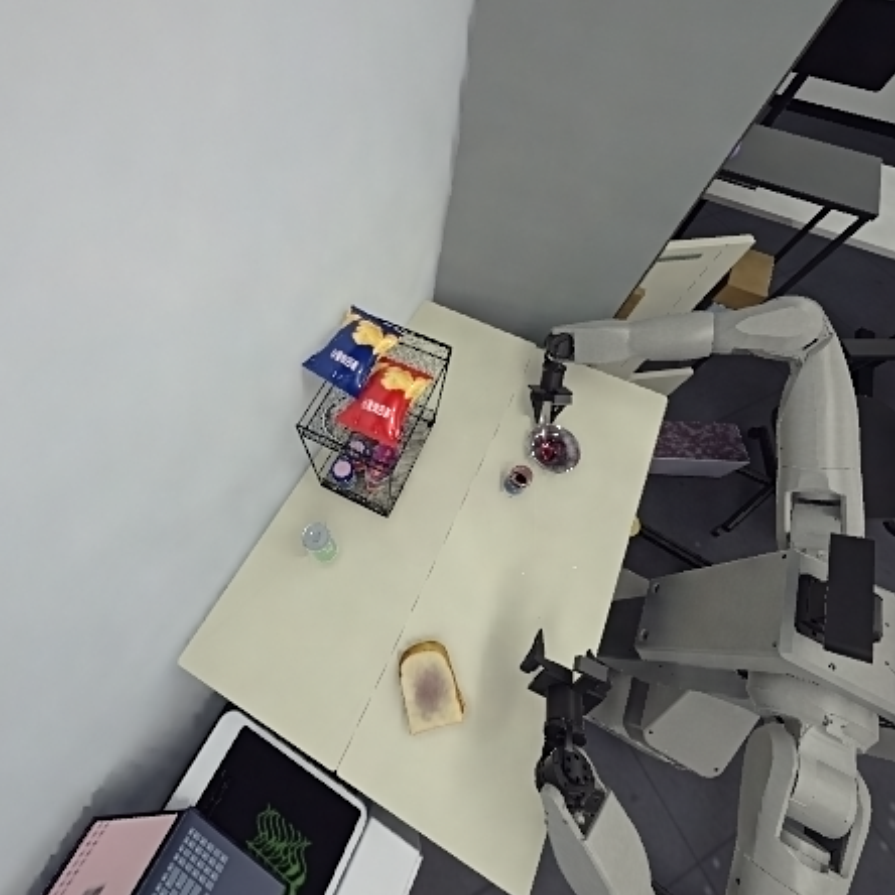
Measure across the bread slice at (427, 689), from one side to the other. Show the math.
Physical size ≈ 11.0 cm
Opposite edges: (403, 696), (455, 683)
Size in the image = √((455 − 403)² + (696 − 683)²) = 54 px
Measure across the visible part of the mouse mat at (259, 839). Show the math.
Physical size ≈ 33.7 cm
Opposite edges: (196, 802), (330, 882)
Size in the image = √((330 − 196)² + (882 − 802)²) = 156 px
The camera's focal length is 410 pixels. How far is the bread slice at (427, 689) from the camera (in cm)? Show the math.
Distance from the camera = focal length × physical size ÷ size in the image = 410 × 11.0 ÷ 54 = 83.5 cm
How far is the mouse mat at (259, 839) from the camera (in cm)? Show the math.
Distance from the camera = focal length × physical size ÷ size in the image = 410 × 33.7 ÷ 156 = 88.6 cm
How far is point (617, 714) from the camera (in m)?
1.294
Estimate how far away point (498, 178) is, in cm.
101.0
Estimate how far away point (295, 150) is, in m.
0.540
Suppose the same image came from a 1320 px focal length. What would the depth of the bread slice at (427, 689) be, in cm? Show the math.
Distance from the camera = focal length × physical size ÷ size in the image = 1320 × 11.0 ÷ 54 = 268.9 cm
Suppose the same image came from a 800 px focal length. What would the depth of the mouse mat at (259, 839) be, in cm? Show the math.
Distance from the camera = focal length × physical size ÷ size in the image = 800 × 33.7 ÷ 156 = 172.8 cm
